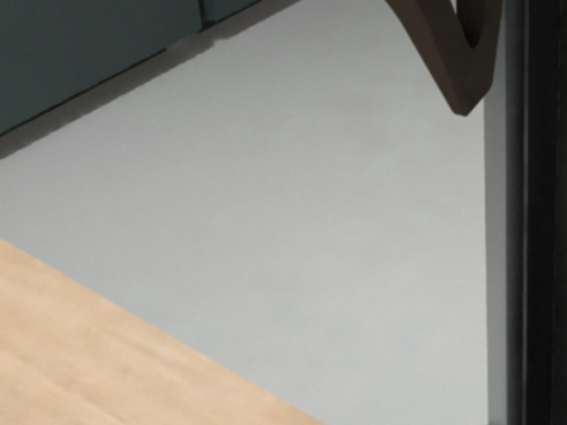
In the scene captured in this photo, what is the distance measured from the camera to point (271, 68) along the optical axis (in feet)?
6.837

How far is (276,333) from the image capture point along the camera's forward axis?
161.4 centimetres

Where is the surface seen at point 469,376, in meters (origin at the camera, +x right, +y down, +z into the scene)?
(0.190, 0.167, 1.527)

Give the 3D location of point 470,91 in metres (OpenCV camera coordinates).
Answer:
(0.041, -0.027, 0.333)

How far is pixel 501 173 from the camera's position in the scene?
0.828 m

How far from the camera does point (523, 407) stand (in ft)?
2.935

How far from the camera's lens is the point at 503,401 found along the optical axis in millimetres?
925

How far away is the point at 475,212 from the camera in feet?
5.786

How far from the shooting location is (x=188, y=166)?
6.231 feet

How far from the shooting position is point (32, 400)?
1.387 feet

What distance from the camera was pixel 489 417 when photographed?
102.3 centimetres
